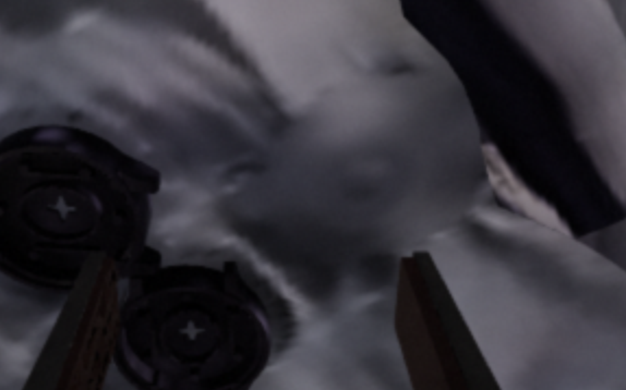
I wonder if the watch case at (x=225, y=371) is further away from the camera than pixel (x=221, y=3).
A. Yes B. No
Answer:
A
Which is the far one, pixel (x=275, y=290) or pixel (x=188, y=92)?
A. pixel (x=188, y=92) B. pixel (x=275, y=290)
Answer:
B
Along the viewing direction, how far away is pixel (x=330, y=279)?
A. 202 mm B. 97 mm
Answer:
A
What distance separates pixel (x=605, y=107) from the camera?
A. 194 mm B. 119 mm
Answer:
A
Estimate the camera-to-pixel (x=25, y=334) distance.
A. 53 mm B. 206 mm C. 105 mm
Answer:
B
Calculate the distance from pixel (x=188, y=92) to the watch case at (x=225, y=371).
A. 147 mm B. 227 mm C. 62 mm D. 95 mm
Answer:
D
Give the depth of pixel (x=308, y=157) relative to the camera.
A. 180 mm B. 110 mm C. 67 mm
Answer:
A
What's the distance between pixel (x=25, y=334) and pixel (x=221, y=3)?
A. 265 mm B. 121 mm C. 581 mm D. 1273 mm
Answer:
B
